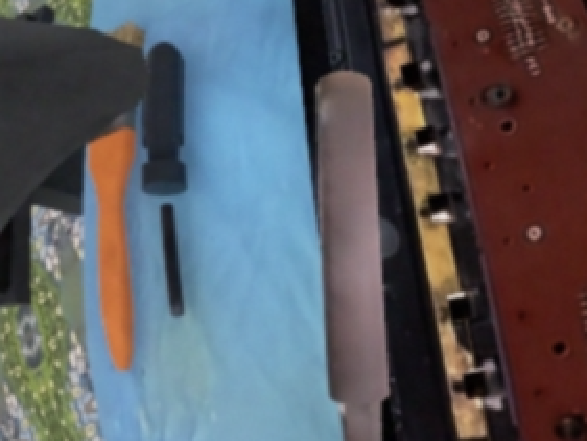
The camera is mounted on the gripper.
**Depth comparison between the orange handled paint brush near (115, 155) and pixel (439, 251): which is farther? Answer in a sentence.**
The orange handled paint brush near (115, 155) is further away.

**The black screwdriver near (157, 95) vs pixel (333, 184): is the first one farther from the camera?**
Yep

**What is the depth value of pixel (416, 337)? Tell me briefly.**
About 16.2cm.

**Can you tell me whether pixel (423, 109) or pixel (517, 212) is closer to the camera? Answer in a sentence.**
That's pixel (517, 212).

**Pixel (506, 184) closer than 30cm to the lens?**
Yep

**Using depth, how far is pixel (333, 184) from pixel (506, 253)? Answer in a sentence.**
I'd say 6.5cm.

